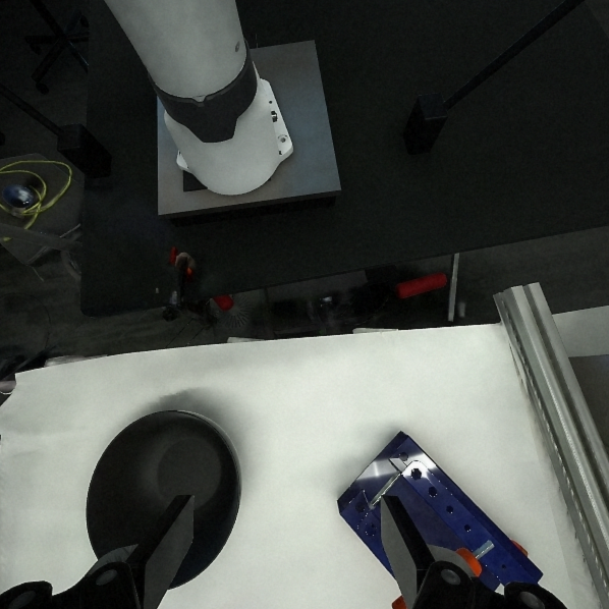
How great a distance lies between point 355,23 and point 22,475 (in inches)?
37.67

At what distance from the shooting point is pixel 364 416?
359 millimetres

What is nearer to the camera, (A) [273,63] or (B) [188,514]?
(B) [188,514]

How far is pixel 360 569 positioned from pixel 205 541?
0.188m

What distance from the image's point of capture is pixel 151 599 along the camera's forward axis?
85 millimetres

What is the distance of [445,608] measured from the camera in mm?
67

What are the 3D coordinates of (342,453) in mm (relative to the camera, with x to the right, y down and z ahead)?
(50, 198, 348)

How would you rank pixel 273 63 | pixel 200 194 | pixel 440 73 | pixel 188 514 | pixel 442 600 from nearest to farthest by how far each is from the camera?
pixel 442 600 < pixel 188 514 < pixel 200 194 < pixel 273 63 < pixel 440 73

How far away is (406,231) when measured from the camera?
0.446 meters

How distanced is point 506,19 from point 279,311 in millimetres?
940

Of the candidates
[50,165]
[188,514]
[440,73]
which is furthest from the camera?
[50,165]

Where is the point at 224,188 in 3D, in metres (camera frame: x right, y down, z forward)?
(-0.123, -0.176, 0.411)

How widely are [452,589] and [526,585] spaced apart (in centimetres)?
2.1

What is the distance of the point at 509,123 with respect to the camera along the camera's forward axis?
49.9cm

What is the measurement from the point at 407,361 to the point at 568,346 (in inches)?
8.90

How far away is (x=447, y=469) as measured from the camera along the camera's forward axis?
0.339 m

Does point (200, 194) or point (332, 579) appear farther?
point (200, 194)

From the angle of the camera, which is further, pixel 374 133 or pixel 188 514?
pixel 374 133

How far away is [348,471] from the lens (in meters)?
0.342

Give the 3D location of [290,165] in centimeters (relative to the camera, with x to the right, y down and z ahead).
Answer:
(-2.2, -22.1, 43.1)

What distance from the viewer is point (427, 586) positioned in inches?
2.87

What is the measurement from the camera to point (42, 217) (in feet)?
2.555

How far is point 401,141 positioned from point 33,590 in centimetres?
62.1
